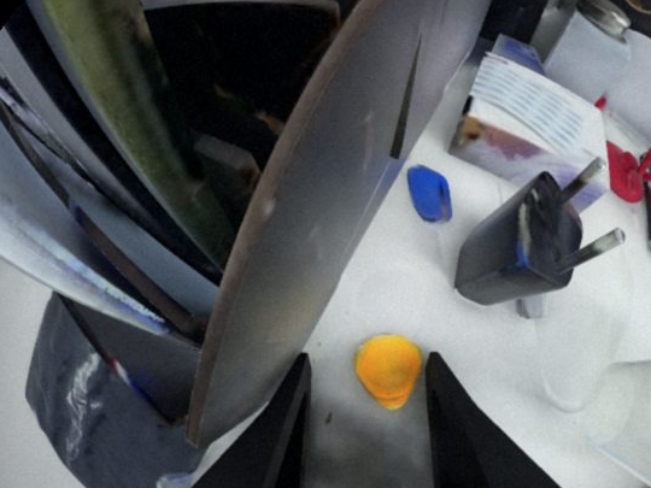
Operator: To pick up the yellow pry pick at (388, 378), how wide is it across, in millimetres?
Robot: It measures about 30 millimetres.
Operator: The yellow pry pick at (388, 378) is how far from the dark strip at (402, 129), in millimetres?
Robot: 96 millimetres
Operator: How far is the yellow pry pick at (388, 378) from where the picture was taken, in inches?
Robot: That's 4.8 inches.
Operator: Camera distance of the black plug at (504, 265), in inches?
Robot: That's 3.4 inches.
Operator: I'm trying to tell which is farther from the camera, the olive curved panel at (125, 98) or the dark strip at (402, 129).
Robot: That's the dark strip.
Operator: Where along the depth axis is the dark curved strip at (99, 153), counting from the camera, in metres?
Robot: I'd say 0.025 metres.
